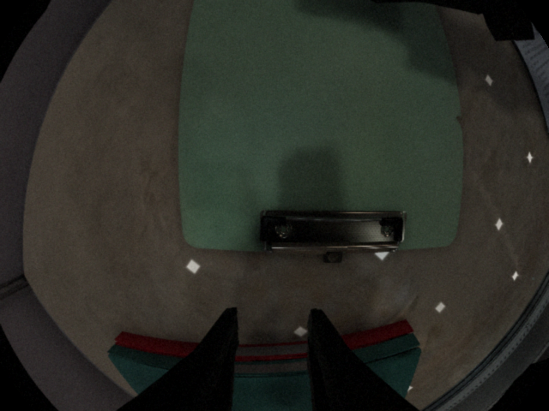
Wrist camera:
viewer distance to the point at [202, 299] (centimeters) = 16.4
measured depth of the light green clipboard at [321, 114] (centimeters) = 13.1
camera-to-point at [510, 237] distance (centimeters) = 13.3
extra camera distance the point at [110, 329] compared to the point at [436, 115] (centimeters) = 6.6
